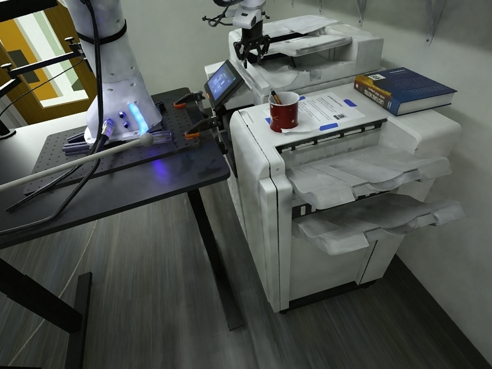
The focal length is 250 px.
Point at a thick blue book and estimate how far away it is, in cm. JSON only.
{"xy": [380, 86], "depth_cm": 83.7}
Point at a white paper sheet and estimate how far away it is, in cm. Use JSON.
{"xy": [316, 117], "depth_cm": 83.4}
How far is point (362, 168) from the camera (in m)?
0.697
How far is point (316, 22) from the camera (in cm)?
114.7
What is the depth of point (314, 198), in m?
0.580
